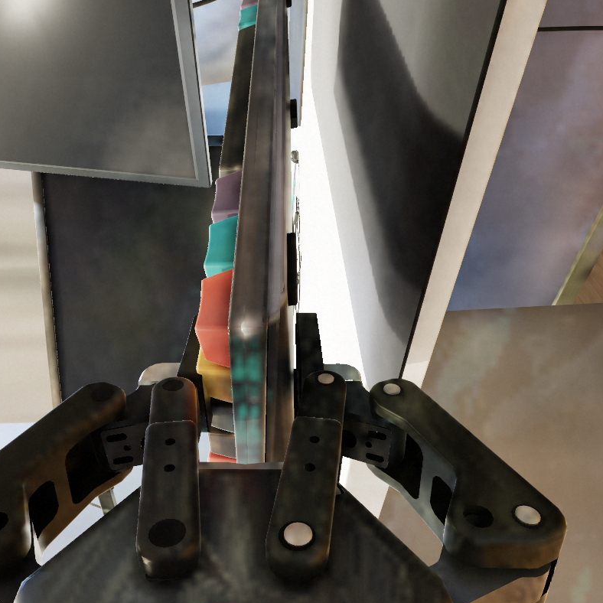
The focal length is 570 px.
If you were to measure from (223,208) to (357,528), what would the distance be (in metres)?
0.106

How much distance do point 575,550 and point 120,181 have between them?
907 millimetres

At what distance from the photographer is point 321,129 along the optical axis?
488 mm

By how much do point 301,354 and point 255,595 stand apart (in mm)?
81

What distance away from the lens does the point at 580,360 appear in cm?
107.5

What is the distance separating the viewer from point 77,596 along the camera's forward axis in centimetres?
10.3

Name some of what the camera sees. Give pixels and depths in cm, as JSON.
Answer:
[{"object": "black mechanical keyboard", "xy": [245, 349], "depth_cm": 15.0}]

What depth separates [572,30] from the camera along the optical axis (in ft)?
3.118

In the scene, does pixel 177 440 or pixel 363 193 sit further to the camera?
pixel 363 193

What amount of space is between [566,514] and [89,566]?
3.000 feet

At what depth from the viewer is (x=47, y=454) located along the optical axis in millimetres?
133

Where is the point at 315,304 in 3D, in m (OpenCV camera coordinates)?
(0.015, 0.003, 0.606)

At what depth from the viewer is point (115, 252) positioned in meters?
0.987

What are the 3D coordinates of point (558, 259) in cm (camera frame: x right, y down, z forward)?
(60.5, -10.1, 135.4)

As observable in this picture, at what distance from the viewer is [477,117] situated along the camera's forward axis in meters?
0.216

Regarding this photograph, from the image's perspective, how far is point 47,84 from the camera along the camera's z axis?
2.373ft

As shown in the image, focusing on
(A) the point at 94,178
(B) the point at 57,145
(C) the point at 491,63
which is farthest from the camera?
(A) the point at 94,178

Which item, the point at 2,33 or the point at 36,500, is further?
the point at 2,33
